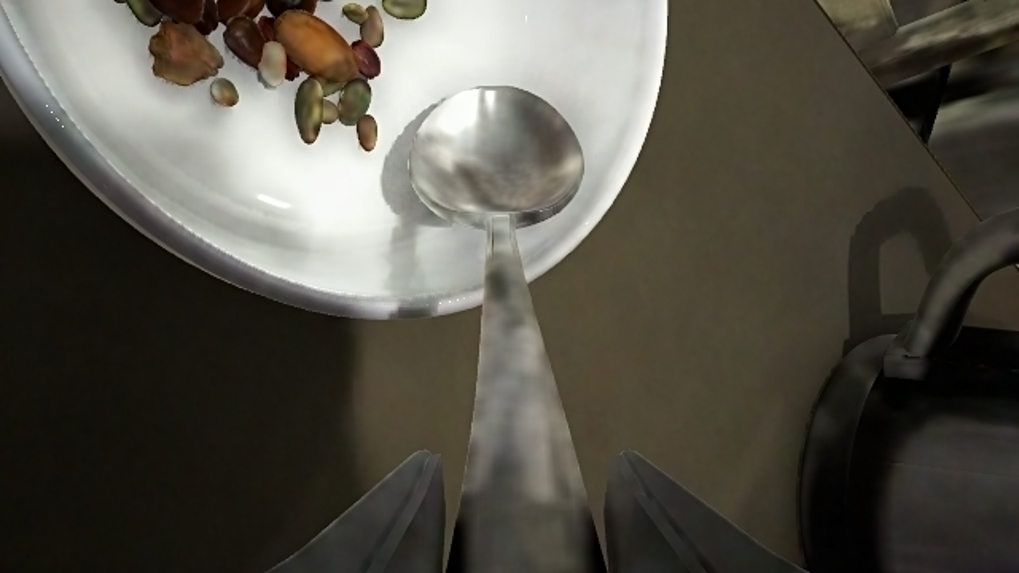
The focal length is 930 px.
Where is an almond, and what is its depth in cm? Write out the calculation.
Pixel: (311, 42)
Endpoints: (295, 9), (372, 150)
Apparent size = sqrt((372 - 295)^2 + (150 - 9)^2) = 161 px
Real size: about 3.8 cm
Distance from the camera = focal length * real size / apparent size = 930 * 3.8 / 161 = 22.0 cm
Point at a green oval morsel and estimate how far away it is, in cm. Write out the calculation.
Pixel: (312, 126)
Endpoints: (308, 78), (308, 144)
Apparent size = 144 - 78 = 66 px
Real size: about 1.6 cm
Distance from the camera = focal length * real size / apparent size = 930 * 1.6 / 66 = 22.5 cm
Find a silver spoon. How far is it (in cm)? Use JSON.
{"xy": [524, 142], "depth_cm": 22.7}
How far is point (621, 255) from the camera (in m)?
0.33
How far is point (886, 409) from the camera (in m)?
0.36
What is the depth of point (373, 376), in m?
0.26
